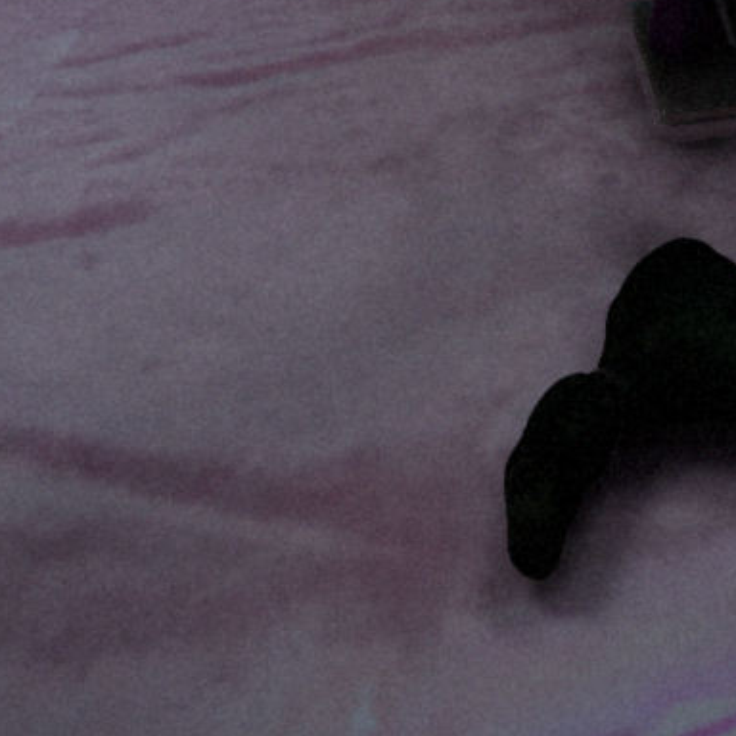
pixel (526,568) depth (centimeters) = 40.2
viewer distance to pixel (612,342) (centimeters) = 44.9
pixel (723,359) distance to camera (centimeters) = 41.7
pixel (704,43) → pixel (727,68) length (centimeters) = 1.7
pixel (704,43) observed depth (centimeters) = 56.7
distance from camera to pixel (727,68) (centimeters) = 56.4
